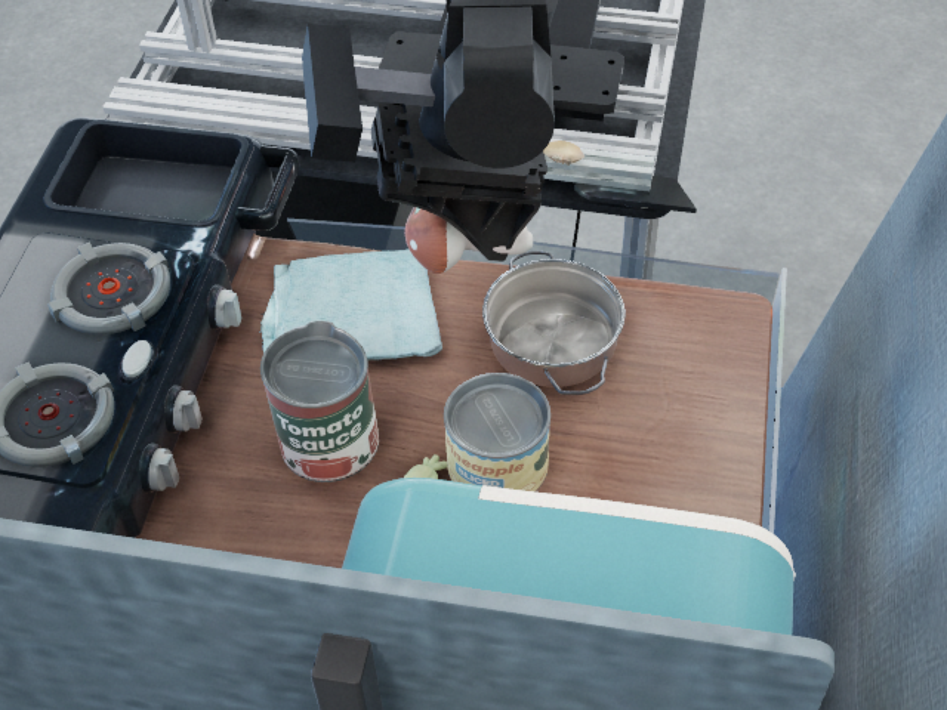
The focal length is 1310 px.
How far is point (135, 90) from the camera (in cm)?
111.1
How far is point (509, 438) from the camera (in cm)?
81.8
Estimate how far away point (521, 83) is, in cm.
65.5
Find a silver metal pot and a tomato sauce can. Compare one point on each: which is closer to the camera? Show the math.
Silver metal pot: at (549, 306), depth ≈ 95.2 cm
Tomato sauce can: at (305, 370), depth ≈ 82.1 cm
Depths: 82.1 < 95.2
Closer: tomato sauce can
